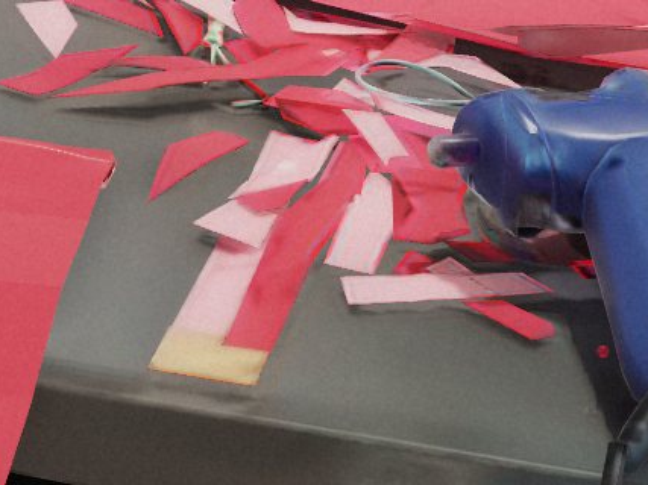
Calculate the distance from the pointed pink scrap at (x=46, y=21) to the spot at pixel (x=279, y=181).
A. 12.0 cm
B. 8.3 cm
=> A
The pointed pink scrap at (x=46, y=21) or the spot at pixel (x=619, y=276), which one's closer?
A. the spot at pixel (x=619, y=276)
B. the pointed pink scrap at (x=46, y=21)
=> A
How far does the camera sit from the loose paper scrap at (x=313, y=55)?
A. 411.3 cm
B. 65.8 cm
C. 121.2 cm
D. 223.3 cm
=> B
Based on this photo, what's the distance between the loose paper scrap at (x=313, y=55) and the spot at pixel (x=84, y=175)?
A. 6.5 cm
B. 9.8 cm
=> B
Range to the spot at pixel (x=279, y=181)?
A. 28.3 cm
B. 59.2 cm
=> B
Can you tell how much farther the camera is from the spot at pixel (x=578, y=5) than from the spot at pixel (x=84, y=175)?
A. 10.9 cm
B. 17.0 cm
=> A
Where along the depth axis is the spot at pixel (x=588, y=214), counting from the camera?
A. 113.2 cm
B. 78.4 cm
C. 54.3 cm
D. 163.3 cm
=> C
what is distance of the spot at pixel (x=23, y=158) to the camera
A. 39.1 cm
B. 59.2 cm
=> B
